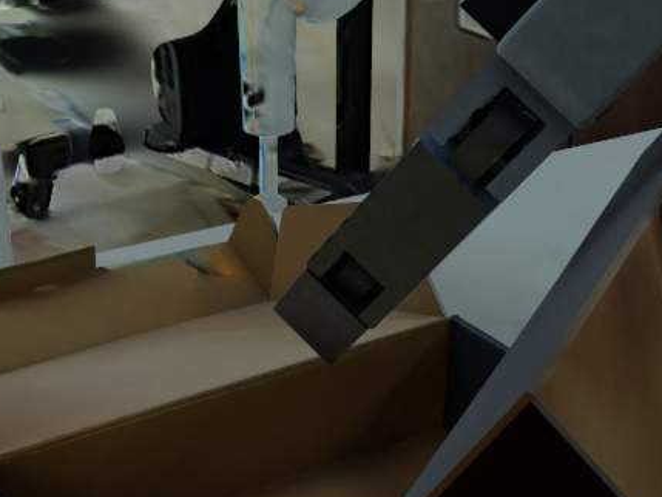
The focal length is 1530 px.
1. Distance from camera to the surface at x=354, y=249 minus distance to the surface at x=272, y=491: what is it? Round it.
About -38 cm.
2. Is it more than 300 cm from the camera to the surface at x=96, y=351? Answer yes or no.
No.
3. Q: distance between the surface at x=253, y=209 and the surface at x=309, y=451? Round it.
About 29 cm.
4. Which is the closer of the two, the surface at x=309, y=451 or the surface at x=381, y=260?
The surface at x=381, y=260.
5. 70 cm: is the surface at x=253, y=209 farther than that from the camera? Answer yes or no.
Yes.
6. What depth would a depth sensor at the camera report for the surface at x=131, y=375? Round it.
About 99 cm.
